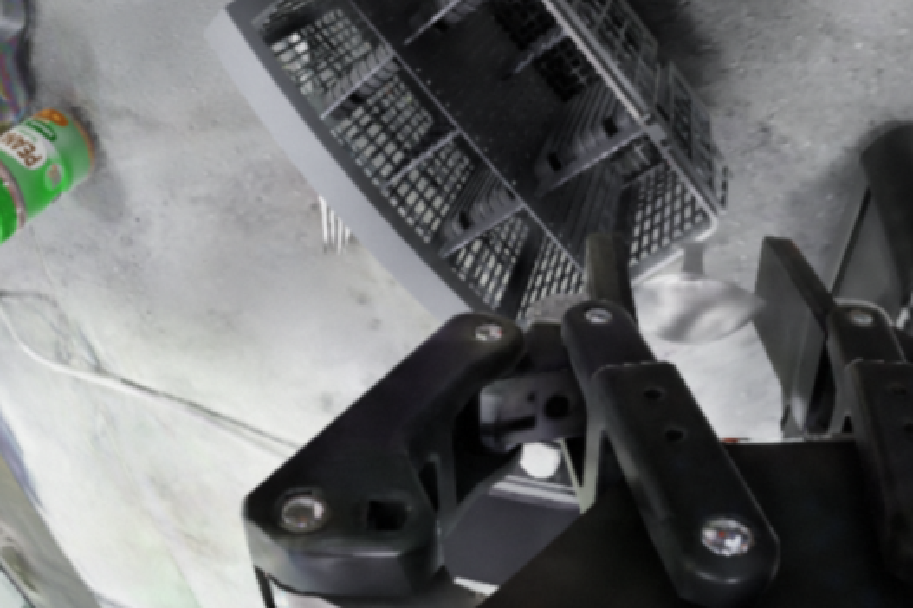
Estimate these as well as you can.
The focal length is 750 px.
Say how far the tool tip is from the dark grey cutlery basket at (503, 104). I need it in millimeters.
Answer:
about 242 mm
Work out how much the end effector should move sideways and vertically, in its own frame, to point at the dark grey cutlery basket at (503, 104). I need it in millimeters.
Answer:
left: 59 mm / down: 15 mm
